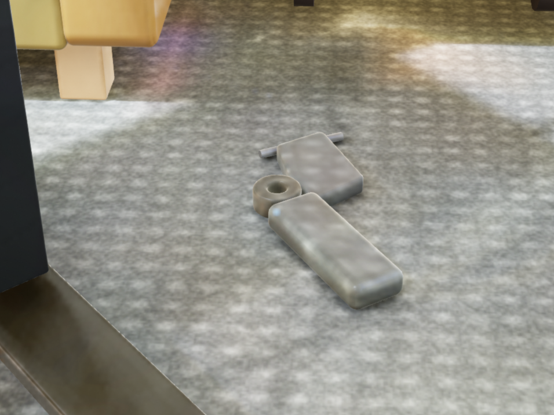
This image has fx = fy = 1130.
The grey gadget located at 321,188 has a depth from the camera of one hundred two centimetres.
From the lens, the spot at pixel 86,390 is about seventy-two centimetres away.
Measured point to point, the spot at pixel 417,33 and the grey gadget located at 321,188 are thirty-eight centimetres apart.
